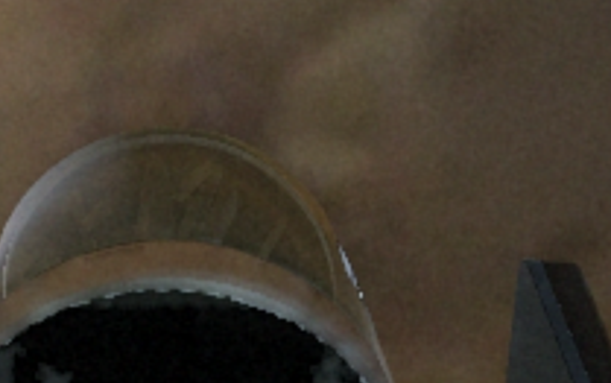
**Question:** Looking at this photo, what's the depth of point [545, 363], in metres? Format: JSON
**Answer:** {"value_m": 0.165}

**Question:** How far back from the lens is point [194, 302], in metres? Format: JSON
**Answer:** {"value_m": 0.187}

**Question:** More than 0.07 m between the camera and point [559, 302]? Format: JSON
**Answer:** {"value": true}

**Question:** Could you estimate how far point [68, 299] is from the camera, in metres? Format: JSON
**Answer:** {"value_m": 0.186}

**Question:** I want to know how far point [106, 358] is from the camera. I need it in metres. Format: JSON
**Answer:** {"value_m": 0.188}

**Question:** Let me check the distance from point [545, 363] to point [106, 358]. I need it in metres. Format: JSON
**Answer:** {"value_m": 0.059}

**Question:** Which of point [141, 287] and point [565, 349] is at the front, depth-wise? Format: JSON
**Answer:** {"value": "point [565, 349]"}

